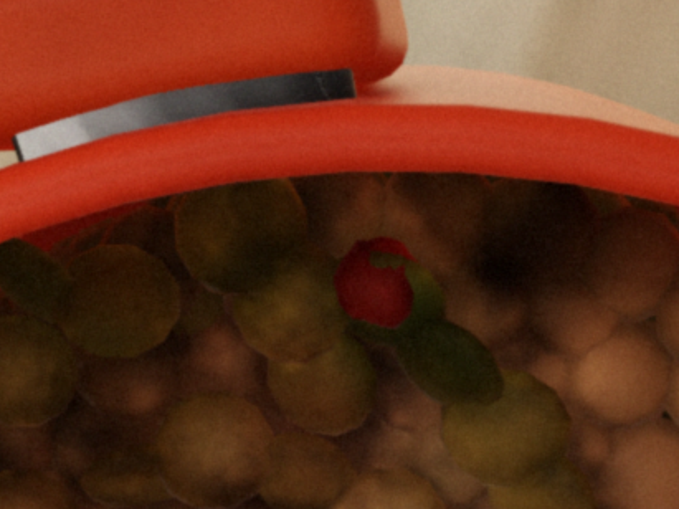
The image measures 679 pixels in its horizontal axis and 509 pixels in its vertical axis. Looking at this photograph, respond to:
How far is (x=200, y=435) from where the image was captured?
0.231 feet

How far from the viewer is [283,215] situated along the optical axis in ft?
0.222

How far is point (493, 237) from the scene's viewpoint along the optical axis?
0.070 m

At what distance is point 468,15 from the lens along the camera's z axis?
12.5 centimetres

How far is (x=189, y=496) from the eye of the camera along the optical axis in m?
0.071

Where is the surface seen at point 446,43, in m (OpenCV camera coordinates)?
(0.009, -0.018, 0.125)

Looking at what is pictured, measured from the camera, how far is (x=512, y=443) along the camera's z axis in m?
0.069

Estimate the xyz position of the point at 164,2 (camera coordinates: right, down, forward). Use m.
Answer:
(-0.005, -0.007, 0.044)

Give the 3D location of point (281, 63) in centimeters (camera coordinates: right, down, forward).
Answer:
(-0.2, -0.6, 4.5)

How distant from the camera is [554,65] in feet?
0.412

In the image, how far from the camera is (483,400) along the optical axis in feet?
0.224

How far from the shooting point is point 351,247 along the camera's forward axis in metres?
0.071
